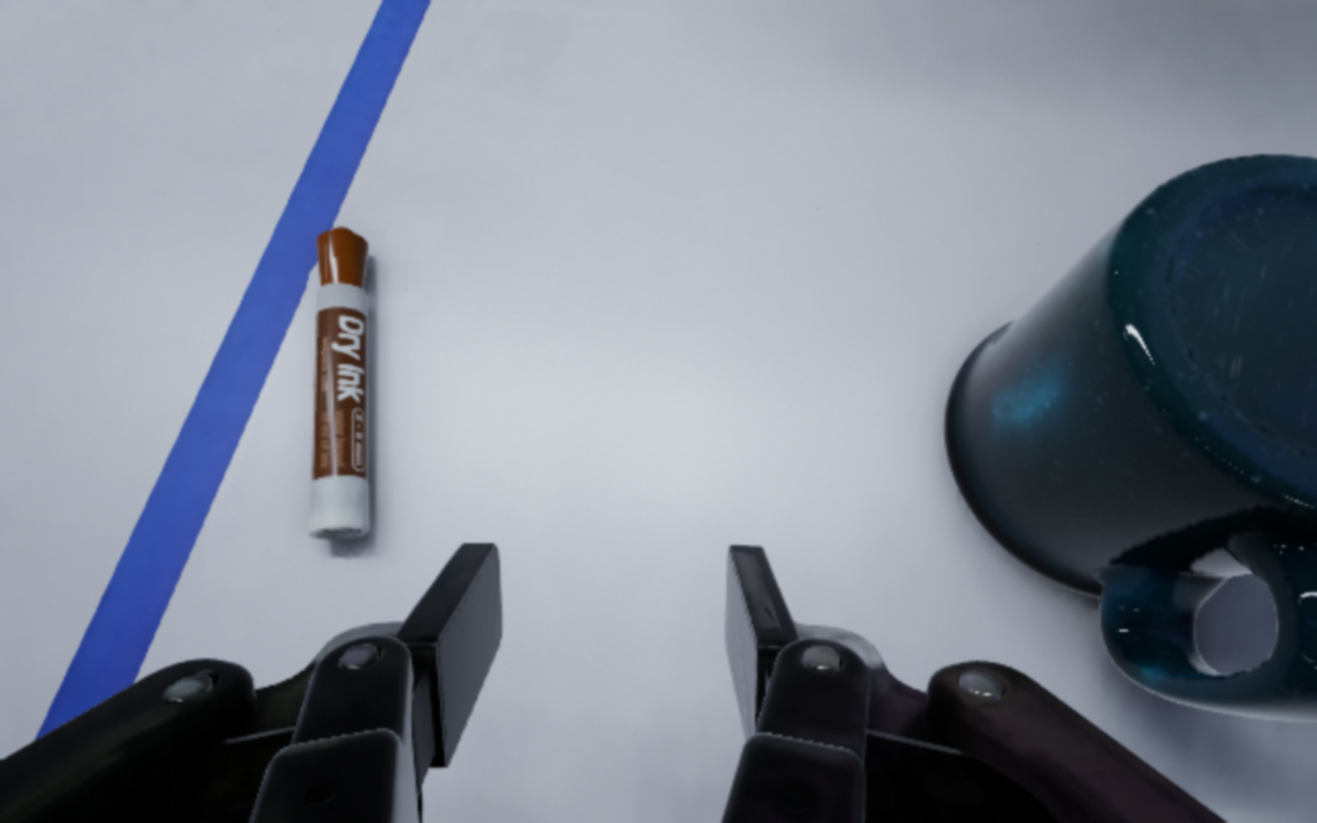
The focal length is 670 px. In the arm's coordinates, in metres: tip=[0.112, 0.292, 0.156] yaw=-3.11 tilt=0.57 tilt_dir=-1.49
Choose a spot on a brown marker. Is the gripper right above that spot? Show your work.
Brown marker: pixel (332, 455)
Spot straight below the gripper: (638, 617)
Error right in the picture: about -0.101 m
Error up in the picture: about 0.050 m
Picture right, in the arm's axes = (cos(yaw), sin(yaw)) = (cos(-3.11), sin(-3.11)) = (-1.000, -0.032)
Picture up, in the arm's axes = (-sin(yaw), cos(yaw)) = (0.032, -1.000)
Move = error right * picture right + error up * picture up = -0.101 * (-1.000, -0.032) + 0.050 * (0.032, -1.000) = (0.103, -0.047) m
Goal = tip + move = (0.112, 0.292) + (0.103, -0.047) = (0.215, 0.245) m
Distance to move = sqrt(0.103^2 + (-0.047)^2) = 0.113 m
Lined up (within 0.02 m)? 0.113 >= 0.02, so no
